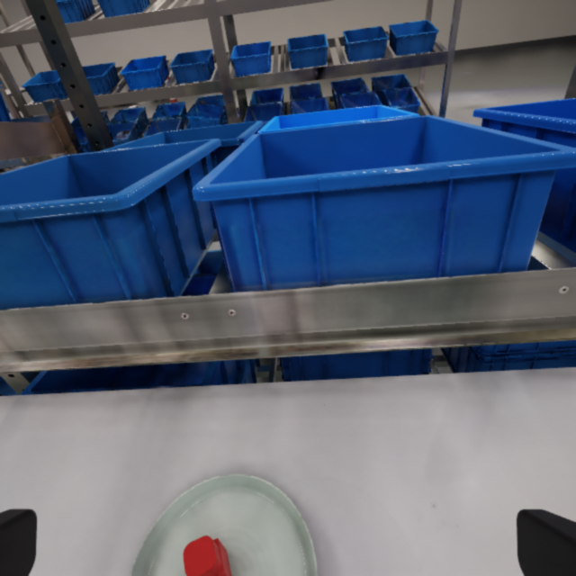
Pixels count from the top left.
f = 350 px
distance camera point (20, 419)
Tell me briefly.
521 mm or so.
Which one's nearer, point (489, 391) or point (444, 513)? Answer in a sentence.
Point (444, 513) is closer.
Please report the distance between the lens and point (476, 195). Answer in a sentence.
I'd estimate 357 mm.
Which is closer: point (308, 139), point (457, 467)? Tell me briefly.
Point (457, 467), I think.
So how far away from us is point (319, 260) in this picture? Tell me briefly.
Estimated at 401 mm.
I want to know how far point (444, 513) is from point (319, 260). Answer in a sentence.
That's roughly 296 mm.
